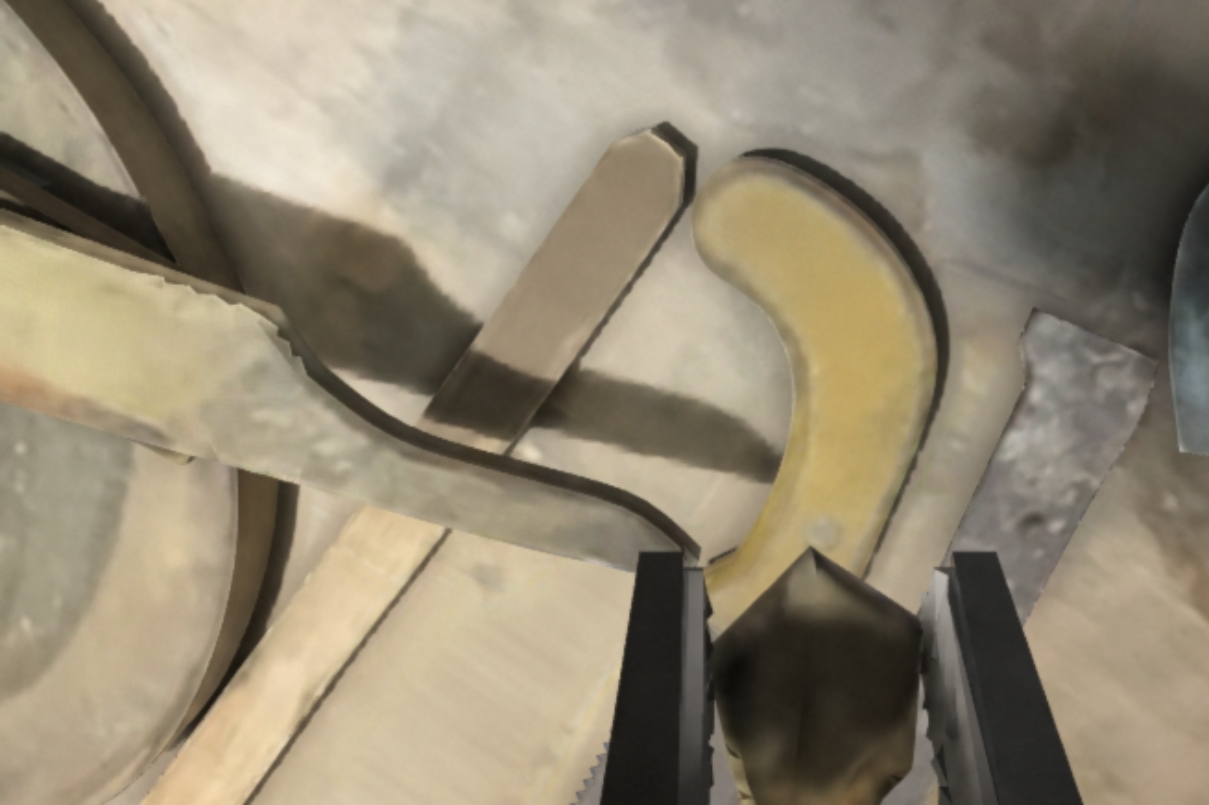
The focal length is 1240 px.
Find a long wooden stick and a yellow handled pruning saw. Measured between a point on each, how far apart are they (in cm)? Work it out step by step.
Long wooden stick: pixel (501, 405), depth: about 38.2 cm
Yellow handled pruning saw: pixel (844, 407), depth: about 36.8 cm
Offset across the image: about 10.4 cm
Depth offset = 38.2 - 36.8 = 1.4 cm
Total distance = sqrt(offset across the image^2 + depth offset^2) = sqrt(10.4^2 + 1.4^2) = 10.5 cm
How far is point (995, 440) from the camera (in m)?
0.388
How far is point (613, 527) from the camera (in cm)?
32.9
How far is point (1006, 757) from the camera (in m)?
0.105
